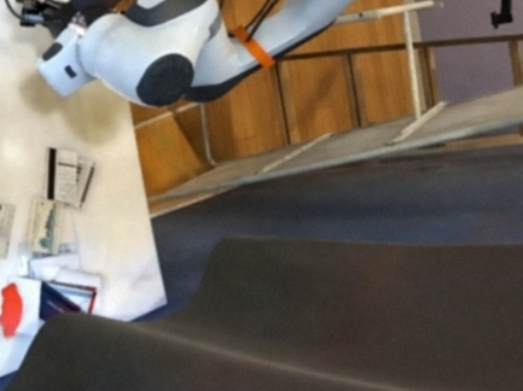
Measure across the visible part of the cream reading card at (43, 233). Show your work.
True size ≈ 8.3 cm
Endpoints: (41, 252), (48, 200)
Size in the image = √((48 - 41)² + (252 - 200)²) = 52 px
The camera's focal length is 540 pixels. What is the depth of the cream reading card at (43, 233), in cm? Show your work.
Depth = focal length × true size / size in the image = 540 × 8.3 / 52 = 86.2 cm
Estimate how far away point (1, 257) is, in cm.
75.3
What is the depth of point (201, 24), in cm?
63.5
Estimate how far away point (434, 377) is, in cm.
50.1
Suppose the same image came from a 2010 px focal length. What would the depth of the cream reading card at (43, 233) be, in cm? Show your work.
Depth = focal length × true size / size in the image = 2010 × 8.3 / 52 = 320.8 cm
